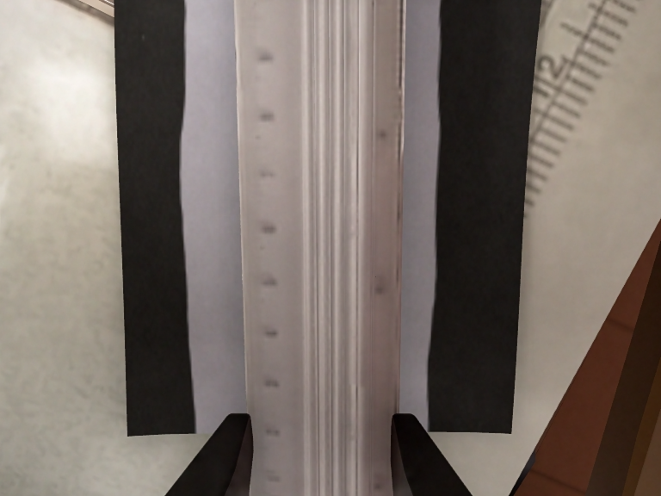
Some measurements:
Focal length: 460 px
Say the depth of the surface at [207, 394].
~0.110 m
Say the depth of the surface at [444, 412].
~0.110 m
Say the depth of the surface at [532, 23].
~0.101 m
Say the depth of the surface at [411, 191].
~0.105 m
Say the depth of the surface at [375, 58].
~0.080 m
